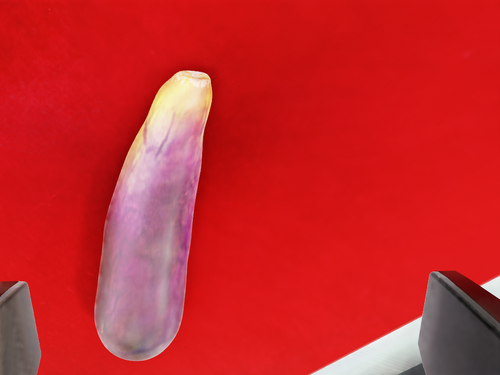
(1) what sideways move puts the gripper in line with the purple eggplant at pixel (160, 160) (centimetres)? Digits only. Positive means right.
Solution: -2.8
(2) Quick one: fingertip distance to the spot at pixel (489, 123) (centimetres)? Digits only.
Solution: 17.5
(3) How far past the fingertips, in the pointing direction, is the purple eggplant (centimetres)? Digits only.
Solution: 10.3
(4) Along the approach axis, how far is the spot at pixel (153, 260) ahead of the jaws (centimetres)? Digits only.
Solution: 10.6
